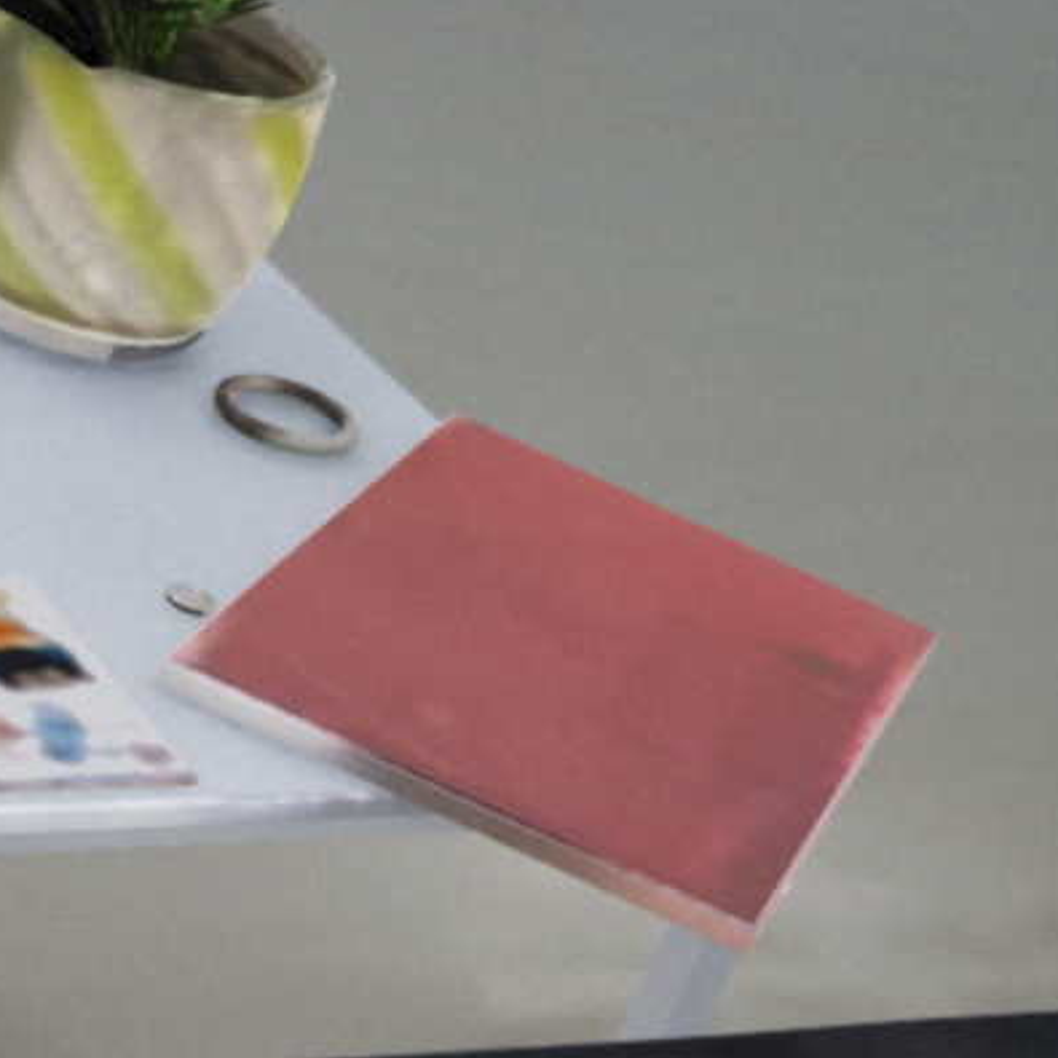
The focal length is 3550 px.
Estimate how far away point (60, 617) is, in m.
1.463
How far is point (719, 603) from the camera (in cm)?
165.3
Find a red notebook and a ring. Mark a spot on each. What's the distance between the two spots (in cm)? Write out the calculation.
Red notebook: at (577, 716), depth ≈ 150.4 cm
Ring: at (255, 384), depth ≈ 172.6 cm
Difference across the image ≈ 21.2 cm
Depth difference = 172.6 - 150.4 = 22.2 cm
Distance = √(difference across the image² + depth difference²) = √(21.2² + 22.2²) = 30.7 cm
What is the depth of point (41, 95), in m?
1.623
